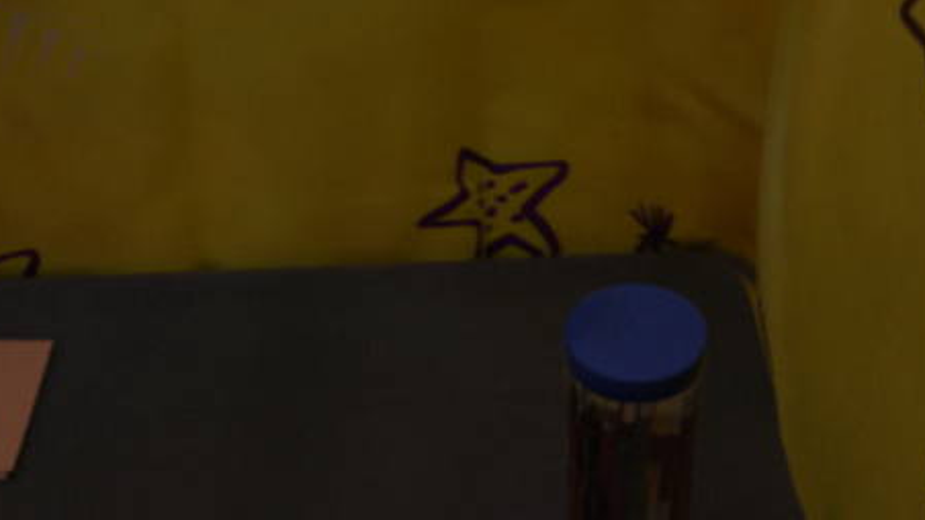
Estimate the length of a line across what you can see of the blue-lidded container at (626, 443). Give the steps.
Physical span ≈ 6.6 cm
Endpoints: (563, 442), (697, 445)
Apparent span = sqrt((697 - 563)^2 + (445 - 442)^2) = 134 px
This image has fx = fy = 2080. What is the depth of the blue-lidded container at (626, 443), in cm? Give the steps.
Distance = focal length * physical span / apparent span = 2080 * 6.6 / 134 = 102.4 cm
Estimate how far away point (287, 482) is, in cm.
118.7
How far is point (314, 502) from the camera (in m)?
1.175
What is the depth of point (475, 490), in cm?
118.4
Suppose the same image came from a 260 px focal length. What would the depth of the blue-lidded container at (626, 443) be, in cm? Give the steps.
Distance = focal length * physical span / apparent span = 260 * 6.6 / 134 = 12.8 cm
